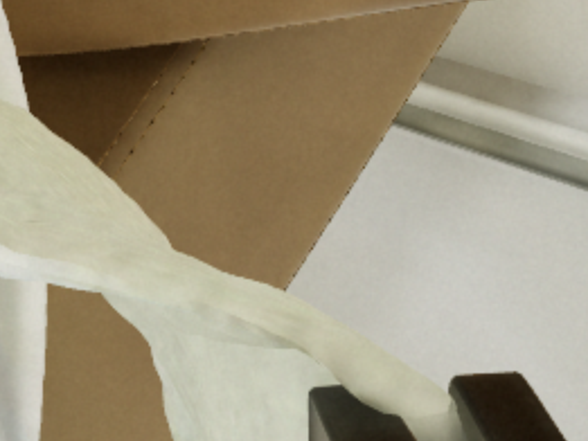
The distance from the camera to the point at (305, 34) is 54 cm.
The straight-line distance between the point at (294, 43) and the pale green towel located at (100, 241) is 37 cm.
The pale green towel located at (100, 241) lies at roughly 17 cm from the camera.
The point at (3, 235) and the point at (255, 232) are 38 cm apart.
